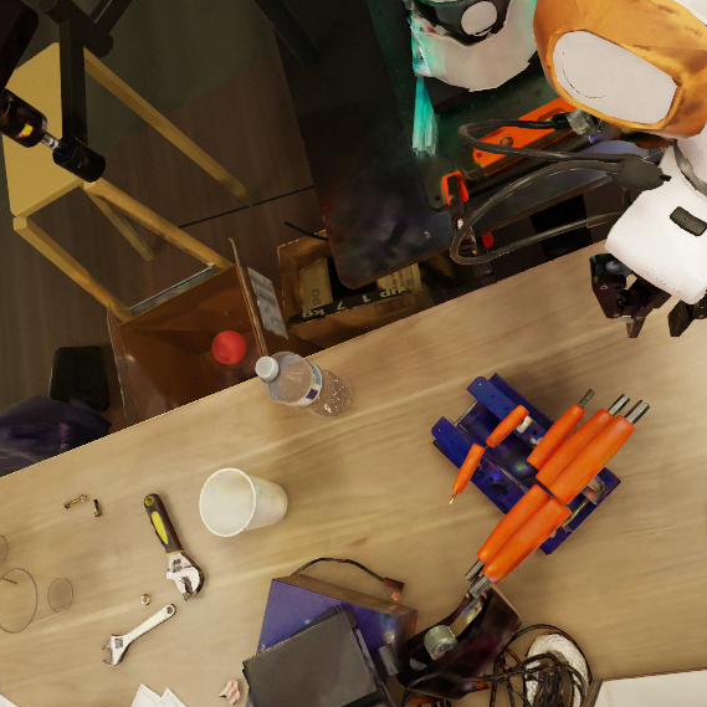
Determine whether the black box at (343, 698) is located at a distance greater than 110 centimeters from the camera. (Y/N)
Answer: N
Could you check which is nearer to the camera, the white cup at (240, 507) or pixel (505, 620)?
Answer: pixel (505, 620)
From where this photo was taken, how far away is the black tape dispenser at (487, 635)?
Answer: 76.5 centimeters
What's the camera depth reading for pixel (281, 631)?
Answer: 83.3 centimeters
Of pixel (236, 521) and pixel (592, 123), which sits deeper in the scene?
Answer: pixel (236, 521)
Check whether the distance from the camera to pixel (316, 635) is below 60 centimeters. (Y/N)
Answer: N
